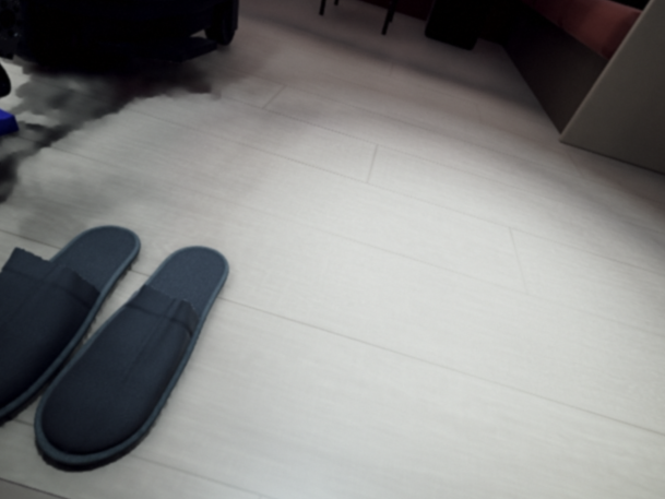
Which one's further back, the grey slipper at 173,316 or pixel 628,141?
pixel 628,141
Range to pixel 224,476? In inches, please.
13.7
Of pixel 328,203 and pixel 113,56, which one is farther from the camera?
pixel 113,56
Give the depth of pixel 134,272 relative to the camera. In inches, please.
19.4
